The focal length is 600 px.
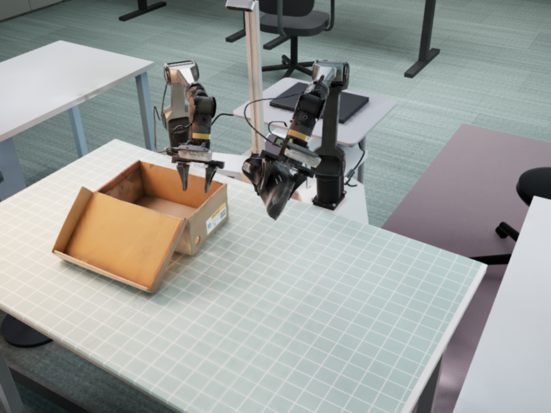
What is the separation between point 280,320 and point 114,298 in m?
0.431

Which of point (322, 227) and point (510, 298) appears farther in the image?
point (322, 227)

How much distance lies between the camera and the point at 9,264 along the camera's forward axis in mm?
1648

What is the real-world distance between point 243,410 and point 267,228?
64.2cm

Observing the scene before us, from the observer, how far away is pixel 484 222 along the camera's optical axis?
3.053m

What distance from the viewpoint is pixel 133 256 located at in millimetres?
1599

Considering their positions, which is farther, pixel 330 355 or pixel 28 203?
pixel 28 203

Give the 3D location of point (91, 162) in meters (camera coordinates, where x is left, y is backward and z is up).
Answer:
(0.649, -2.112, 0.154)

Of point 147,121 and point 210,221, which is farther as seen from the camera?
point 147,121

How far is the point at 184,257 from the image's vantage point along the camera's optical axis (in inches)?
65.58

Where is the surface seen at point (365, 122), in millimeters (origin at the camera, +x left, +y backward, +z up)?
(-329, -2206, 308)

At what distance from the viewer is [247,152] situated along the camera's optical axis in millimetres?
2334

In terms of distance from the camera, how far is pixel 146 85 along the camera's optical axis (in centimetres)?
292.2

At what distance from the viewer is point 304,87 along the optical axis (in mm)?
2438

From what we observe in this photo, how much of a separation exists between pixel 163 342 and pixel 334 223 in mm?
643

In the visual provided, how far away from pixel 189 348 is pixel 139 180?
2.262 ft

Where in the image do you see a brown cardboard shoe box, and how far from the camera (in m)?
(139, 238), 1.613 m

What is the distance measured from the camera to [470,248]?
288.3cm
